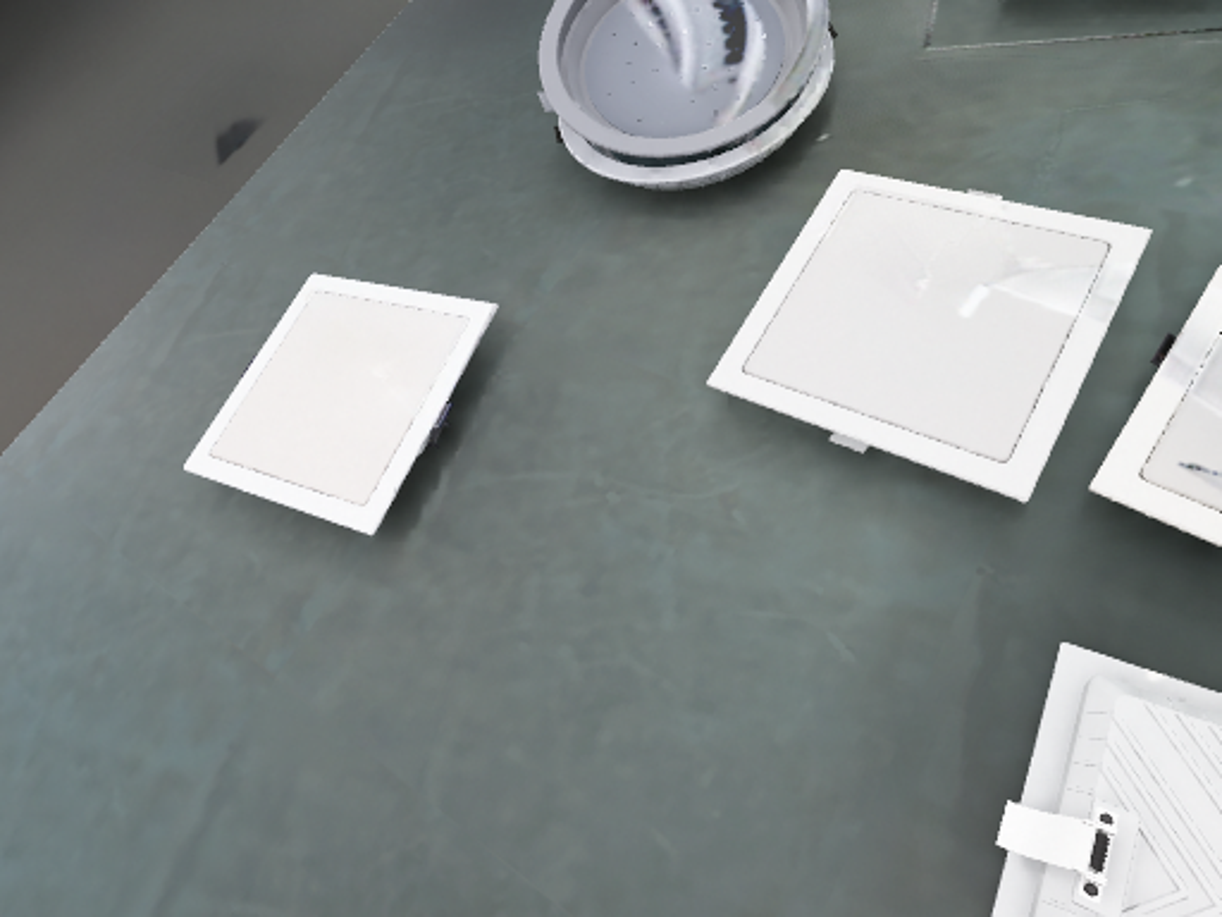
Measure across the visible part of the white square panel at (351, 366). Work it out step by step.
True span: about 12.1 cm
Edges: (287, 482), (387, 303)
Span in the image = sqrt((387 - 287)^2 + (482 - 303)^2) = 205 px
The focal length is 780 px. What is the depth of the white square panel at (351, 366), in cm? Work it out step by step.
Distance from the camera = focal length * true span / span in the image = 780 * 12.1 / 205 = 46.0 cm
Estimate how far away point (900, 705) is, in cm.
31.4
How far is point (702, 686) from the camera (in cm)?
34.0
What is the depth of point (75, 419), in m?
0.555
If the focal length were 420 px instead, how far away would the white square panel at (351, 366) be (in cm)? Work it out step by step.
Distance from the camera = focal length * true span / span in the image = 420 * 12.1 / 205 = 24.8 cm
